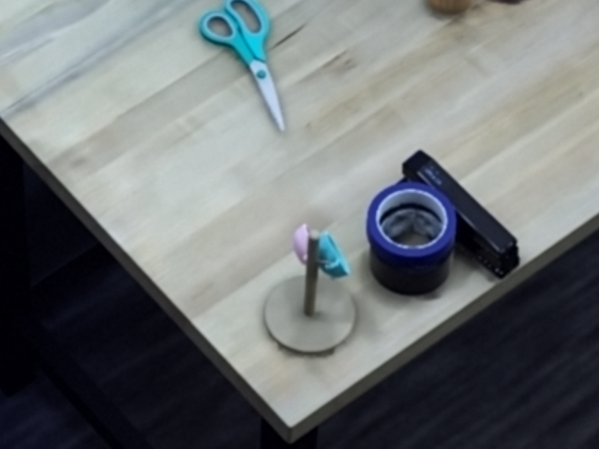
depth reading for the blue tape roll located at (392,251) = 13 ft.
